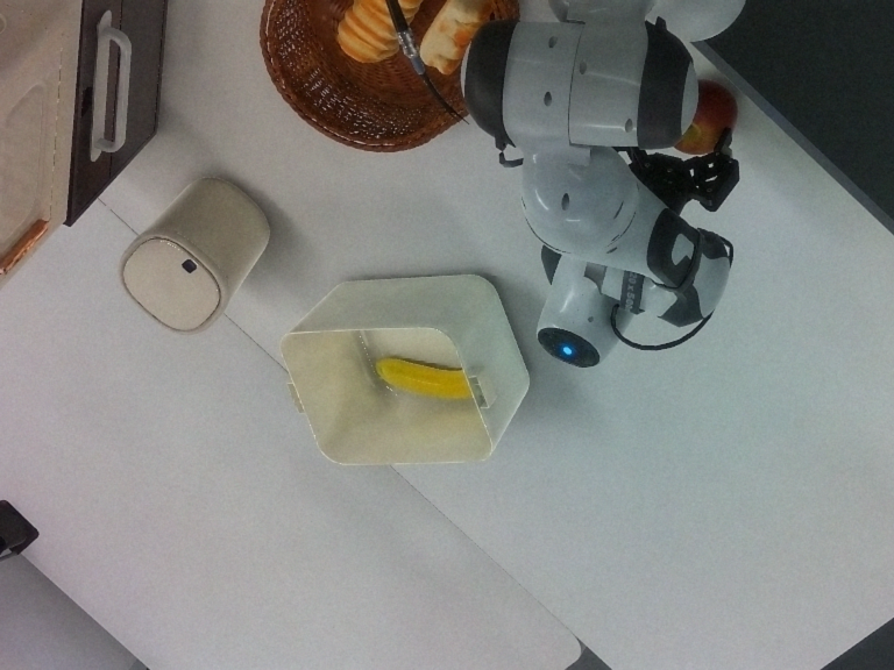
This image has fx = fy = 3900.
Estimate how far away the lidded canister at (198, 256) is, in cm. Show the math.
Real size: about 18.3 cm
Opposite edges: (143, 311), (253, 202)
Size in the image = sqrt((253 - 143)^2 + (311 - 202)^2) = 155 px
Depth = focal length * real size / size in the image = 3900 * 18.3 / 155 = 460.5 cm
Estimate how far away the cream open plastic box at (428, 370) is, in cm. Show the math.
Real size: about 27.7 cm
Opposite edges: (290, 378), (524, 365)
Size in the image = sqrt((524 - 290)^2 + (378 - 365)^2) = 234 px
Depth = focal length * real size / size in the image = 3900 * 27.7 / 234 = 461.7 cm
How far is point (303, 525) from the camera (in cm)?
490.0
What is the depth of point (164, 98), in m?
4.580
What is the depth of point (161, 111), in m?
4.594
